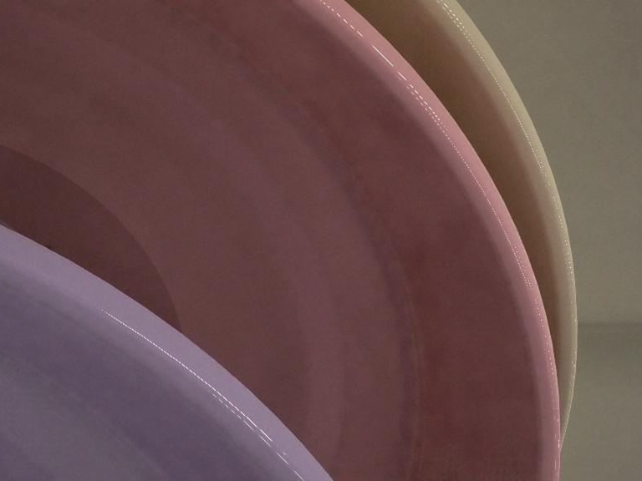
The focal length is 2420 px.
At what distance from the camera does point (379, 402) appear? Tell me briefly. Close to 37.8 centimeters.
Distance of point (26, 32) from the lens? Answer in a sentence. I'd say 35.1 centimeters.
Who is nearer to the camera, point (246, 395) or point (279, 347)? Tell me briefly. Looks like point (246, 395).
